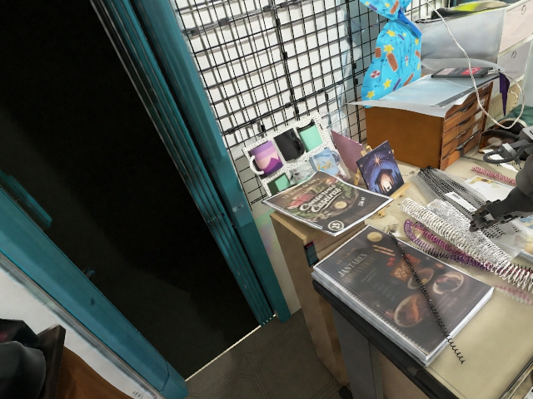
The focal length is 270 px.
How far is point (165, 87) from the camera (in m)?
0.78
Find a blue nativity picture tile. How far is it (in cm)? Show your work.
Pixel: (386, 168)
Edge pixels: (371, 150), (390, 195)
Apparent span = sqrt((390 - 371)**2 + (195 - 150)**2) = 49 px
Physical span ~ 15.2 cm
Depth = focal length * physical span / apparent span = 270 * 15.2 / 49 = 83.8 cm
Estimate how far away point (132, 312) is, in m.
1.75
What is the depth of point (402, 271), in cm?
61.1
